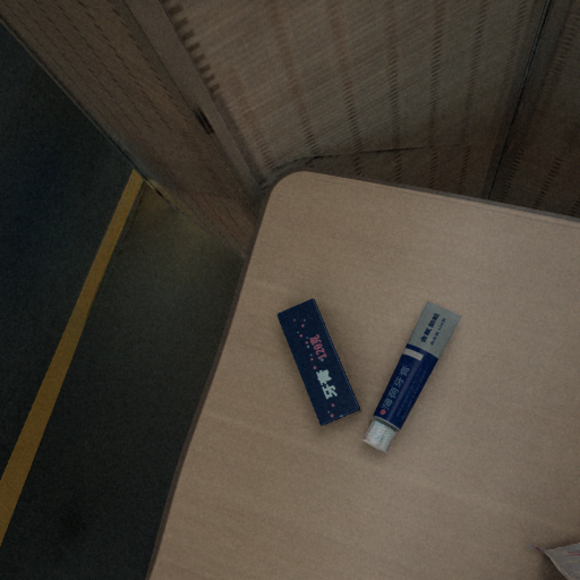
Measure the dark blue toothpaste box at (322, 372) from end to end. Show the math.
True size ≈ 14.5 cm
Endpoints: (295, 306), (342, 420)
Size in the image = √((342 − 295)² + (420 − 306)²) = 123 px
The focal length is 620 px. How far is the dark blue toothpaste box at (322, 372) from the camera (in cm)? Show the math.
Depth = focal length × true size / size in the image = 620 × 14.5 / 123 = 73.1 cm
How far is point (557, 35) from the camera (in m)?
0.866
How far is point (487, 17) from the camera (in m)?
0.785
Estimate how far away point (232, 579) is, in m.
0.723
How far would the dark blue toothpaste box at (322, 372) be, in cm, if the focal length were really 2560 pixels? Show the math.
Depth = focal length × true size / size in the image = 2560 × 14.5 / 123 = 301.8 cm
